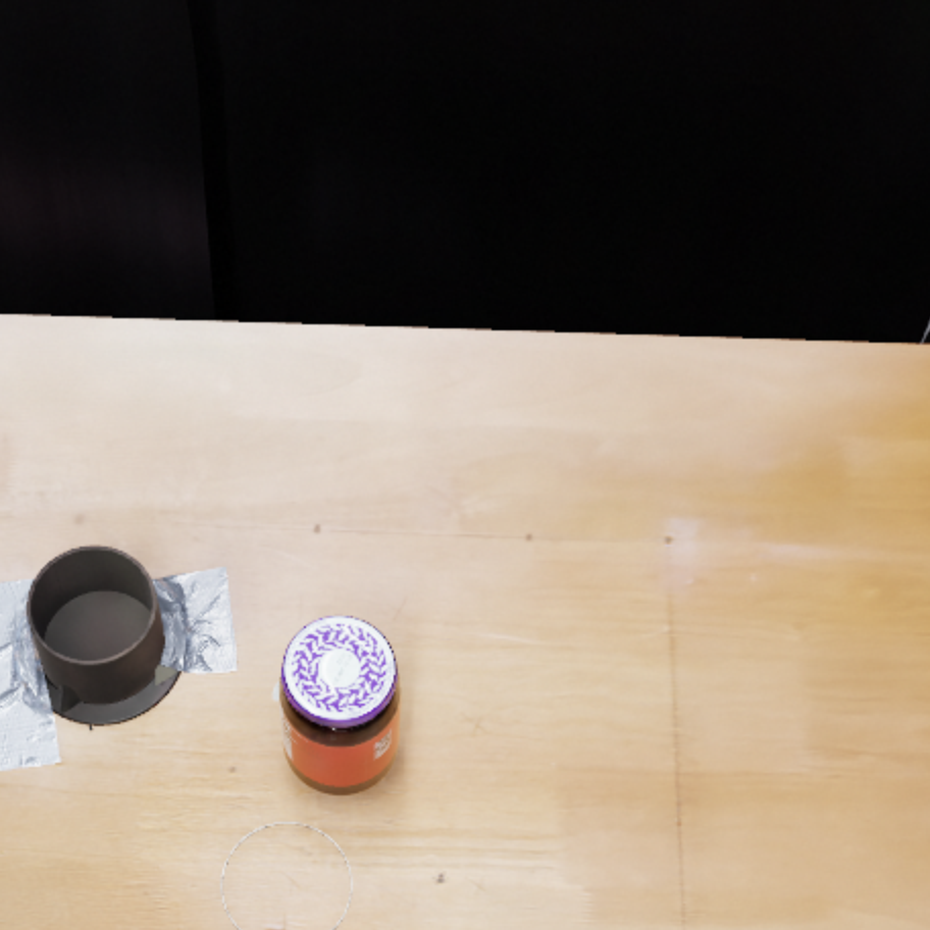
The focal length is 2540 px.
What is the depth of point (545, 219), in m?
2.031
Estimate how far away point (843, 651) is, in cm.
157.6
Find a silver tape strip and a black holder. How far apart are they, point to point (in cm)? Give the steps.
Silver tape strip: pixel (25, 716), depth ≈ 158.4 cm
Black holder: pixel (102, 631), depth ≈ 160.1 cm
Difference across the image ≈ 7.1 cm
Depth difference = 160.1 - 158.4 = 1.7 cm
Total distance = √(difference across the image² + depth difference²) = √(7.1² + 1.7²) = 7.3 cm
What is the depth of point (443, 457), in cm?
164.4
